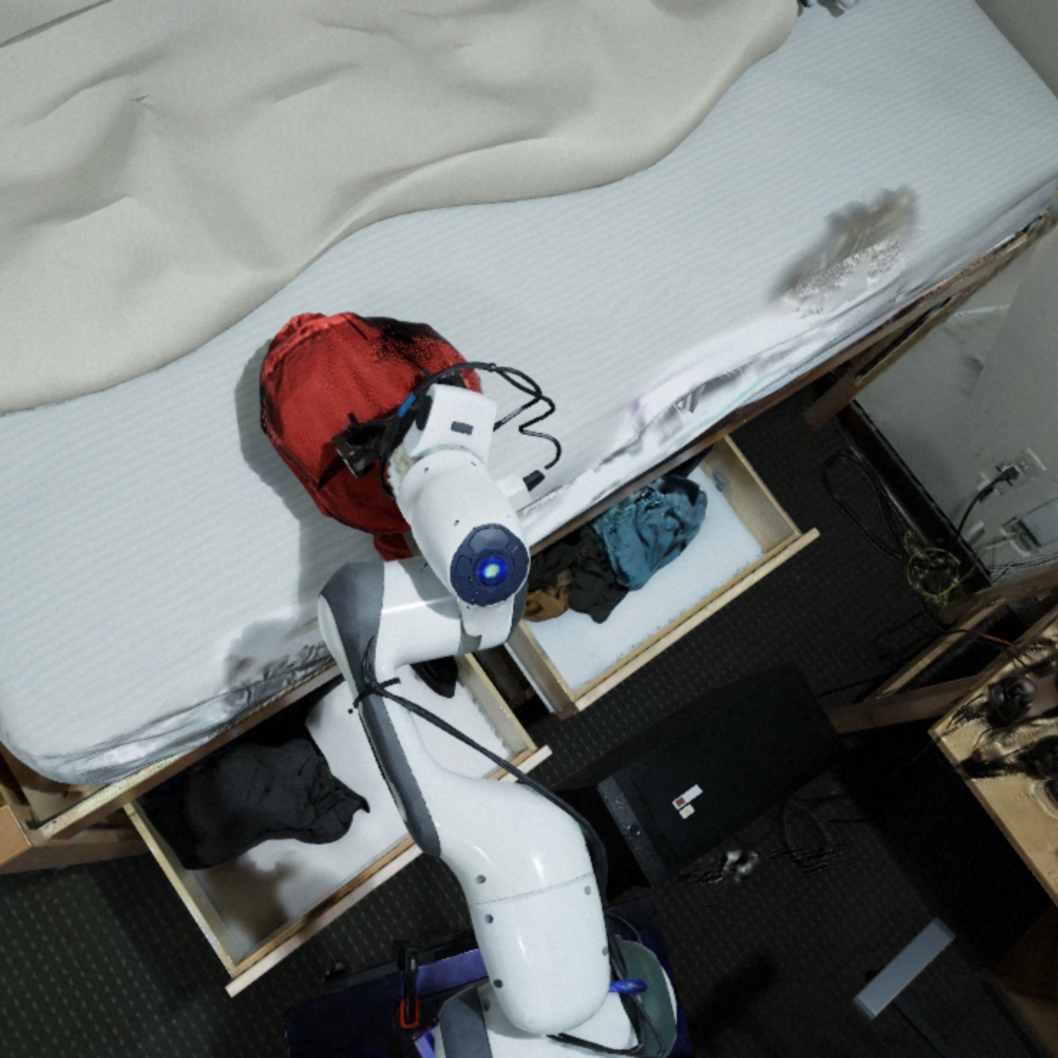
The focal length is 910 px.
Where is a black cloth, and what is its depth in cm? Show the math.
Position in the image: (257, 774)
Opposite edges: (159, 834), (336, 777)
Size in the image = sqrt((336 - 159)**2 + (834 - 777)**2) = 186 px
Real size ~ 29.3 cm
Depth = focal length * real size / size in the image = 910 * 29.3 / 186 = 143.3 cm
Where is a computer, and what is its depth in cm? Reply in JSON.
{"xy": [650, 807], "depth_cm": 185.7}
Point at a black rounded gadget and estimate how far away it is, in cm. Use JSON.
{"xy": [1055, 792], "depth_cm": 164.1}
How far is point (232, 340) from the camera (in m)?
1.161
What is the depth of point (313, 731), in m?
1.667
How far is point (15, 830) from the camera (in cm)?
111.9
